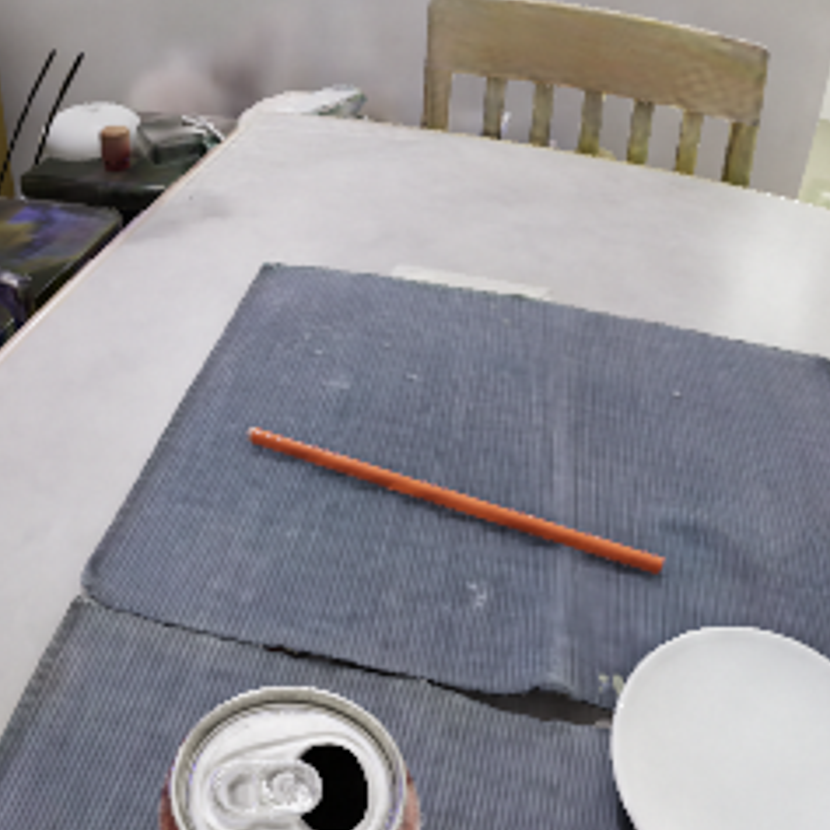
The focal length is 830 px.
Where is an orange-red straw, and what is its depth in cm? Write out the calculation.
Location: (446, 495)
Endpoints: (249, 435), (661, 566)
Size in pixels = sqrt((661 - 249)^2 + (566 - 435)^2) = 432 px
True size: about 22.7 cm
Distance from the camera = focal length * true size / size in pixels = 830 * 22.7 / 432 = 43.6 cm
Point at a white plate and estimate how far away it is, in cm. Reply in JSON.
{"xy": [803, 751], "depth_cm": 28.9}
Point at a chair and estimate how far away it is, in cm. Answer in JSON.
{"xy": [691, 64], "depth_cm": 83.5}
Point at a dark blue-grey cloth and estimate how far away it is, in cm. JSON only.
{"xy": [344, 562], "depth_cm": 38.8}
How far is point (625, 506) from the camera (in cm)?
41.7
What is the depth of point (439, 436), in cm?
46.2
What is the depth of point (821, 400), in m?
0.491
